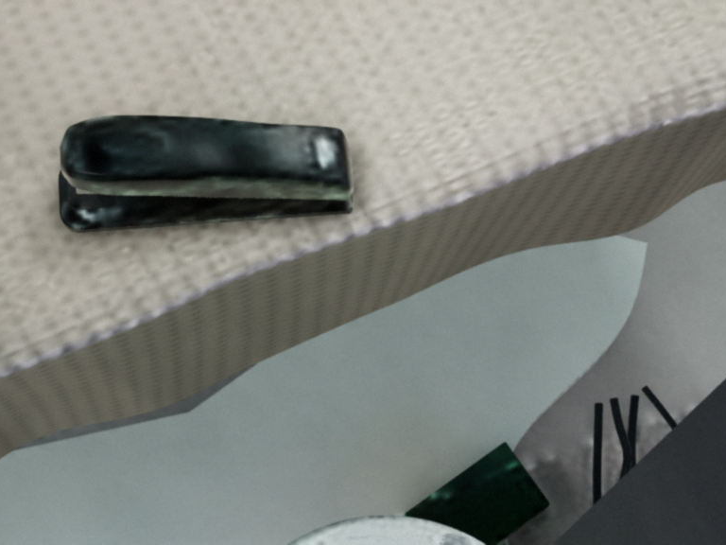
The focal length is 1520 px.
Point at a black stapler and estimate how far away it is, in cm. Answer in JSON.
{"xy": [164, 152], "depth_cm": 59.6}
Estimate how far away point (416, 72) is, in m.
0.662
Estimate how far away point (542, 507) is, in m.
1.294
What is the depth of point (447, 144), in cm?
65.1
